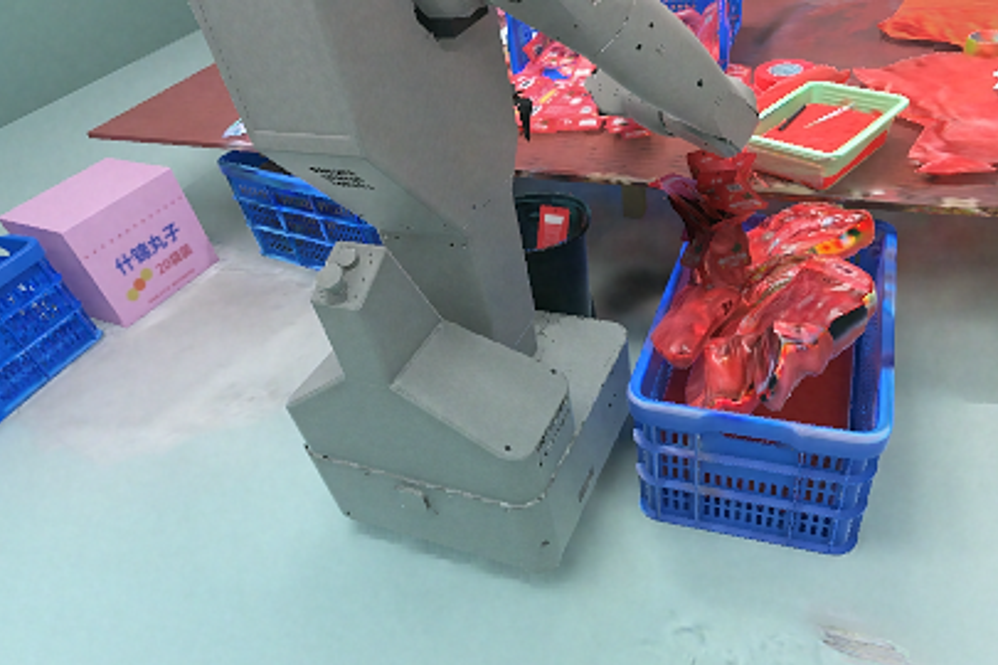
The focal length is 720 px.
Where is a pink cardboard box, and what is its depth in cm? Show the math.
Pixel: (121, 240)
Endpoints: (74, 176), (149, 312)
Size in pixels = √((149 - 74)² + (312 - 176)²) = 155 px
Actual size ≈ 45.9 cm
Distance = focal length × actual size / size in pixels = 720 × 45.9 / 155 = 213.2 cm
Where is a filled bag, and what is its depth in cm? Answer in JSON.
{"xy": [824, 301], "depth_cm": 121.0}
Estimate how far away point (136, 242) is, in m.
2.11
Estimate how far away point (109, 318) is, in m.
2.15
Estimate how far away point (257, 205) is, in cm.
221.5
